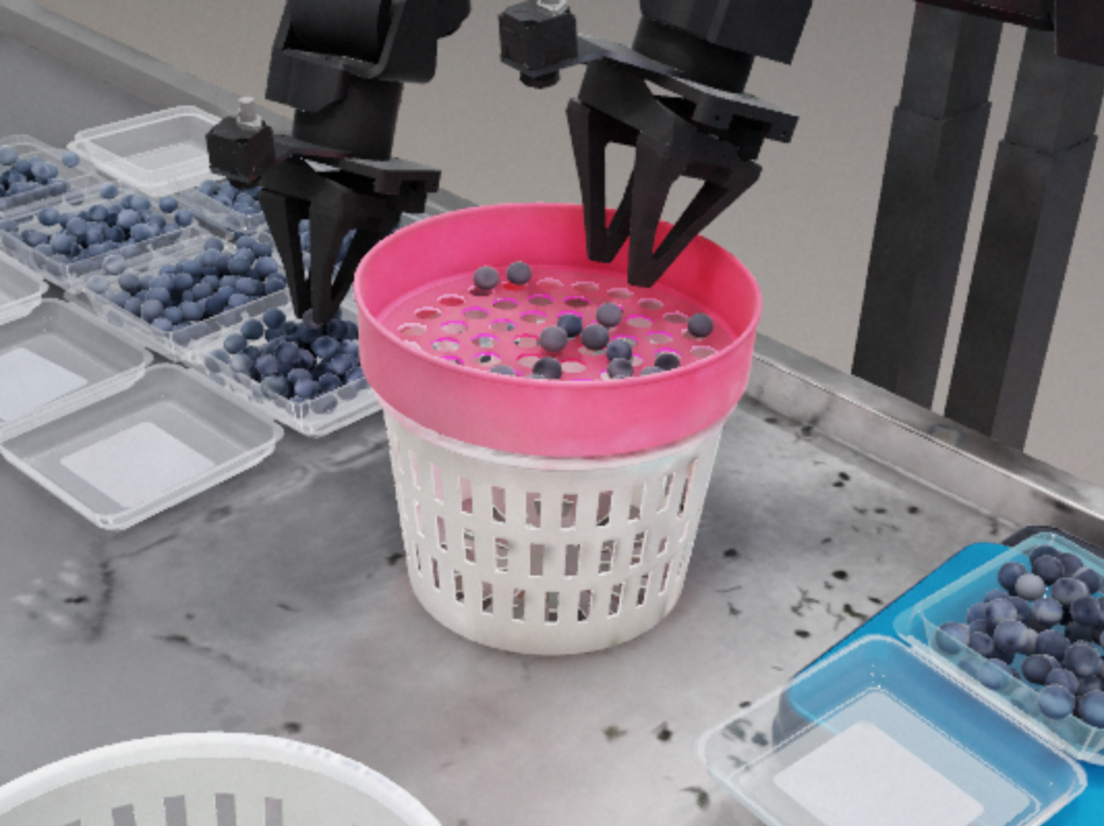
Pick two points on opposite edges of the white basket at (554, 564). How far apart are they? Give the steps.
Physical span ~ 14.3 cm
Edges: (399, 519), (695, 531)
Span in pixels = sqrt((695 - 399)**2 + (531 - 519)**2) = 296 px
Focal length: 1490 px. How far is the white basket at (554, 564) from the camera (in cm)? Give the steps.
Depth = focal length * physical span / span in pixels = 1490 * 14.3 / 296 = 72.0 cm
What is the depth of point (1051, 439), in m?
2.629
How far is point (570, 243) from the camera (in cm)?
79.3
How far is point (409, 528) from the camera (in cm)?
72.4
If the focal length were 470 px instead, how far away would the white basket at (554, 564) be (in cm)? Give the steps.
Depth = focal length * physical span / span in pixels = 470 * 14.3 / 296 = 22.7 cm
